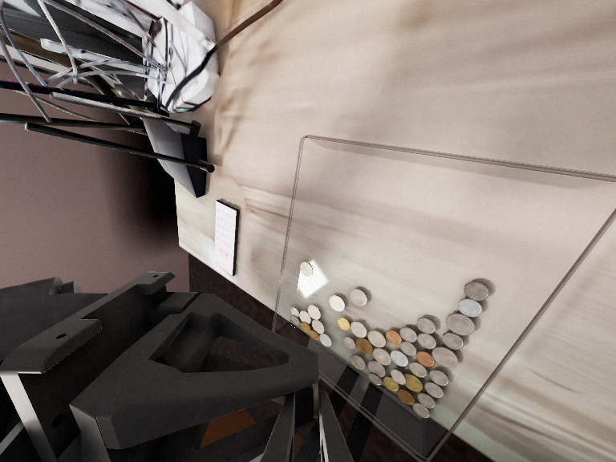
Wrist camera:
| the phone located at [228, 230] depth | 41.4cm |
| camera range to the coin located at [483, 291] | 19.1cm |
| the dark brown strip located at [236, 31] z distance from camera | 29.4cm |
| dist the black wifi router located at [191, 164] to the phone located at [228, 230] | 13.7cm |
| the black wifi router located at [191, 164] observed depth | 36.2cm |
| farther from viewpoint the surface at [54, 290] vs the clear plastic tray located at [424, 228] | the clear plastic tray located at [424, 228] |
